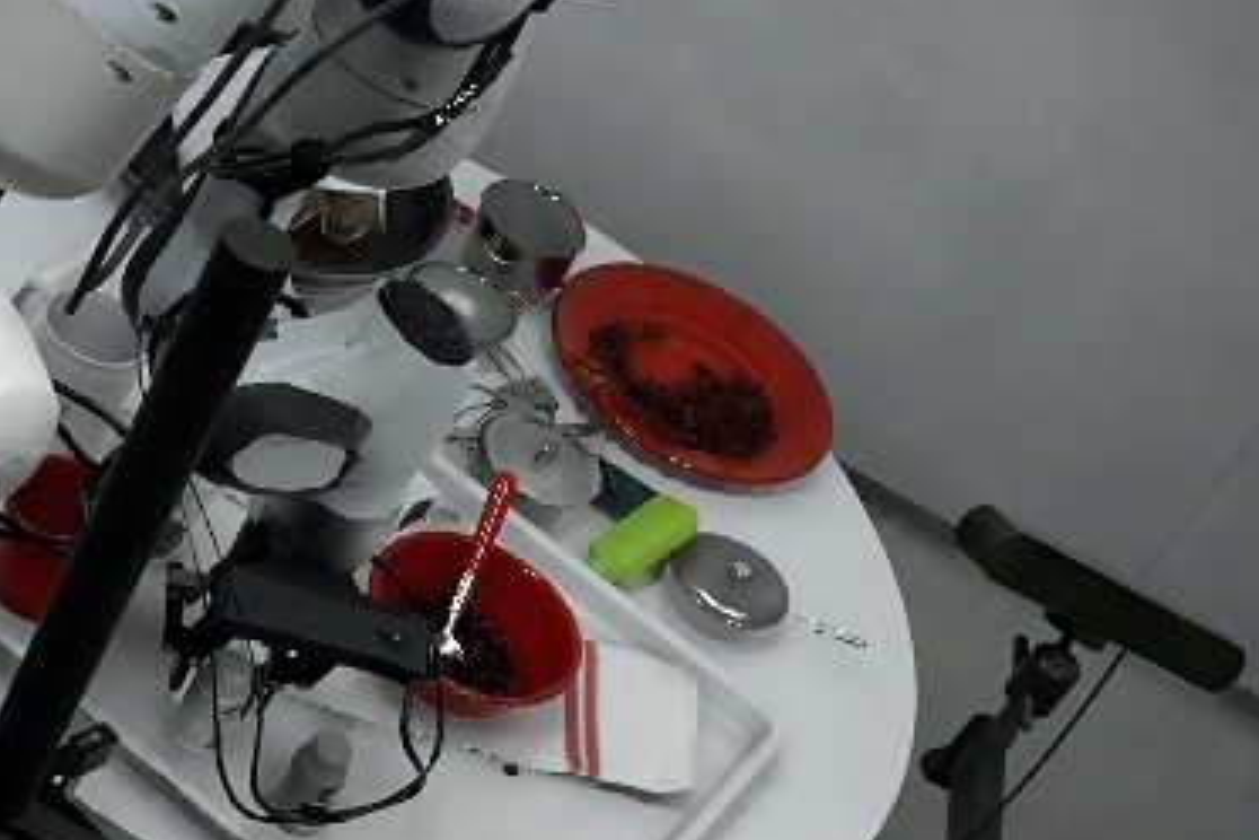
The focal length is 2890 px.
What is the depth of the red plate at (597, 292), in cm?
242.4
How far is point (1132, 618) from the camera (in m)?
1.422
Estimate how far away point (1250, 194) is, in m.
2.436
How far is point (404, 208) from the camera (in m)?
2.419
